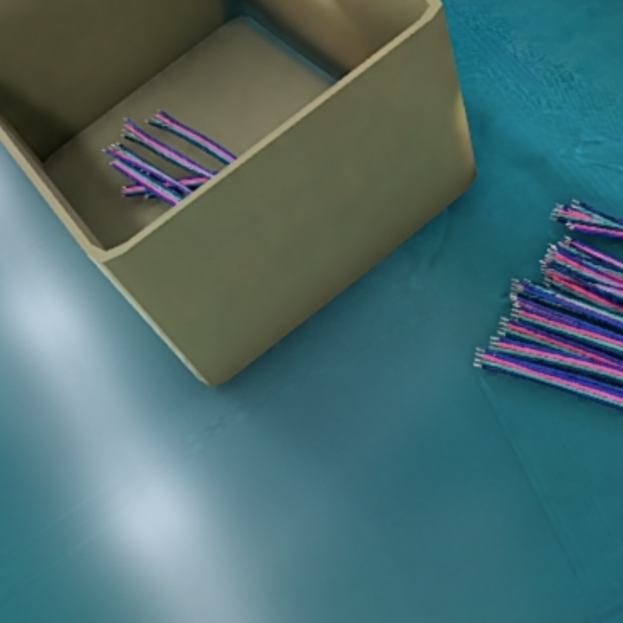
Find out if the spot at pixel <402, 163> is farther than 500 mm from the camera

no

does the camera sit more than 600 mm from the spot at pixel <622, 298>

no

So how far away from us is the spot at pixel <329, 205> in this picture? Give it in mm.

250 mm

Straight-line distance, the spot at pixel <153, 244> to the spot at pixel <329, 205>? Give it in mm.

58 mm

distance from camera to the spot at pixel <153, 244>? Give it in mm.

220 mm

